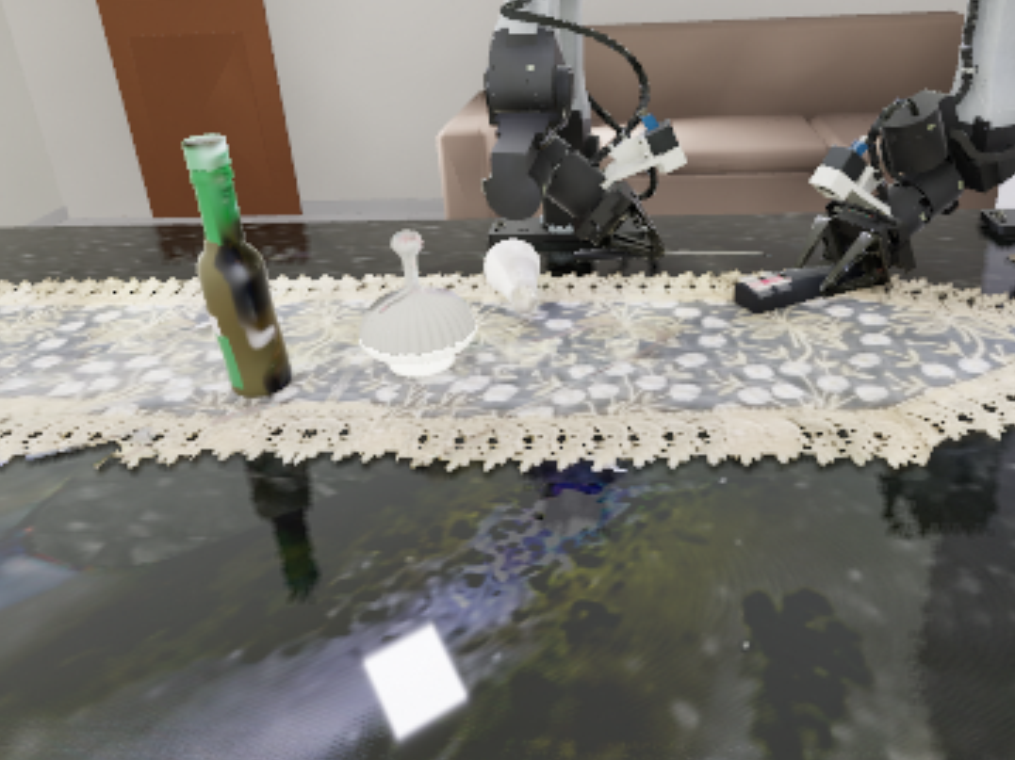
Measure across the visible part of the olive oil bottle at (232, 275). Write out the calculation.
True span ≈ 19.7 cm
Endpoints: (204, 169), (264, 395)
Apparent span = √((264 - 204)² + (395 - 169)²) = 234 px
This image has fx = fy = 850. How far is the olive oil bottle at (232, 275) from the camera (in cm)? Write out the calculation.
Distance = focal length · true span / apparent span = 850 · 19.7 / 234 = 71.6 cm
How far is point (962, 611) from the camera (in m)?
0.48
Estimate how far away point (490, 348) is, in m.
0.81
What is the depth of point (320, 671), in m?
0.47
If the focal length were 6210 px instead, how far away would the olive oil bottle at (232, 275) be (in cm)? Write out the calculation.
Distance = focal length · true span / apparent span = 6210 · 19.7 / 234 = 522.8 cm
